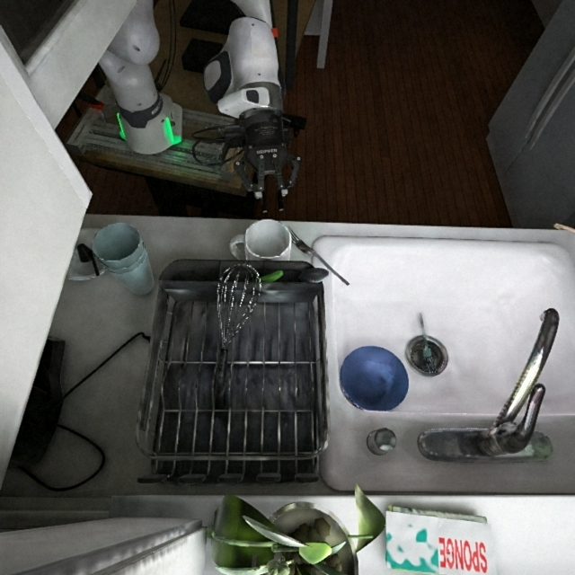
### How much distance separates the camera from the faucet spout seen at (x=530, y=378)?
70.4 cm

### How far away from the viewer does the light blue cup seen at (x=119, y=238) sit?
79.9 cm

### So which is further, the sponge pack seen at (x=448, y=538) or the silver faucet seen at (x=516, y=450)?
the silver faucet

